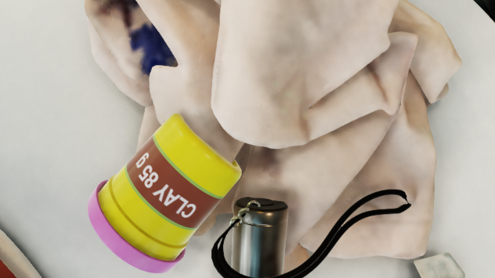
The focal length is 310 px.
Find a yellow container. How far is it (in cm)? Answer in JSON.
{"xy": [179, 176], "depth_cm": 10.7}
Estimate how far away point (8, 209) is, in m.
0.141
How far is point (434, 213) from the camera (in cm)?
18.0
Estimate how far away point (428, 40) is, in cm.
14.0
